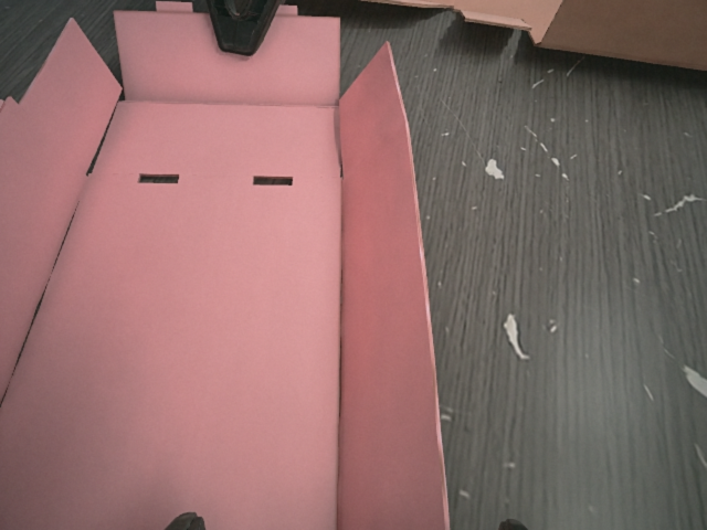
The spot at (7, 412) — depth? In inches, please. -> Roughly 5.3 inches.
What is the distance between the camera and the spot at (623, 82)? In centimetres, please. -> Looks like 22.9 centimetres.
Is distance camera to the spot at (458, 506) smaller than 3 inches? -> No.
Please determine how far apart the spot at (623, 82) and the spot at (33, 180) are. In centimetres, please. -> About 26.2 centimetres, straight-line.
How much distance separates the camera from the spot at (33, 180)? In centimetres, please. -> 15.4 centimetres.
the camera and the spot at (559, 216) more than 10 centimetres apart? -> Yes.
